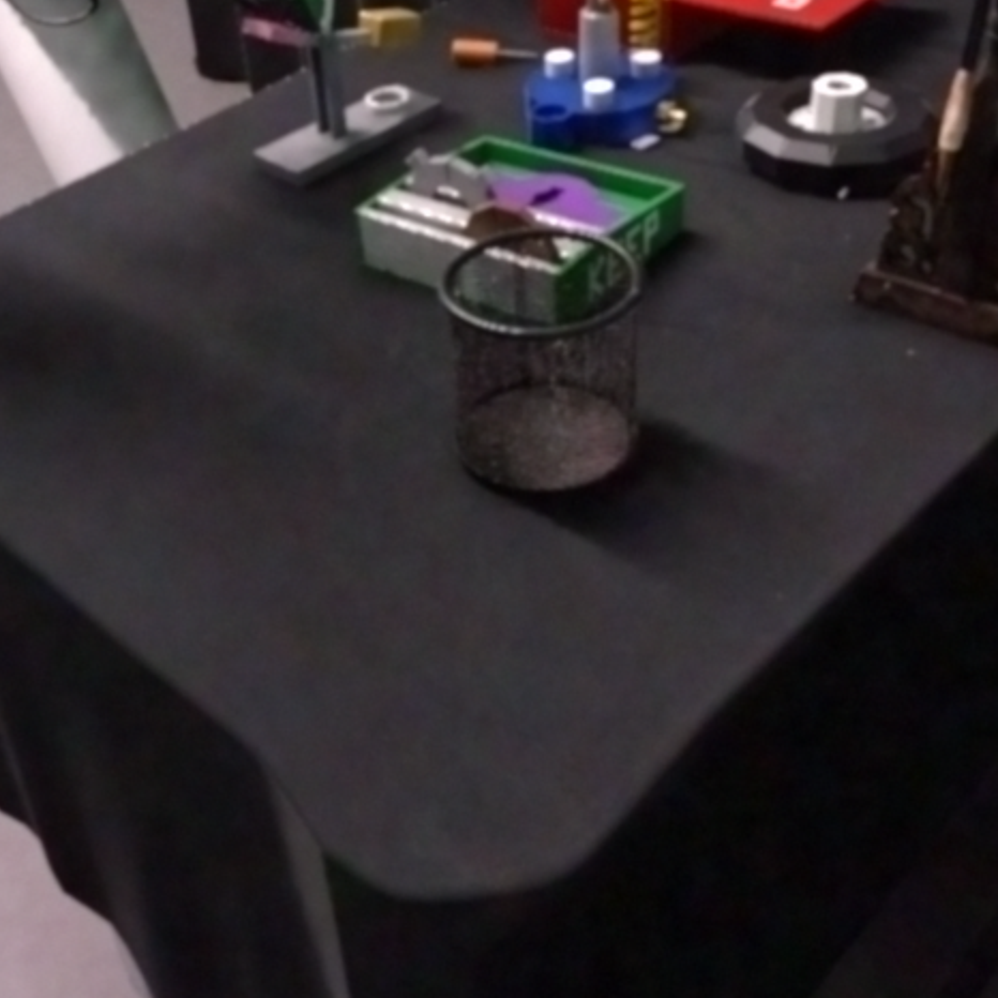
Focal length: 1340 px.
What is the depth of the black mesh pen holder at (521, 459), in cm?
62.2
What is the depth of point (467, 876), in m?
0.463
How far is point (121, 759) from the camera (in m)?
0.654
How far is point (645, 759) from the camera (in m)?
0.494
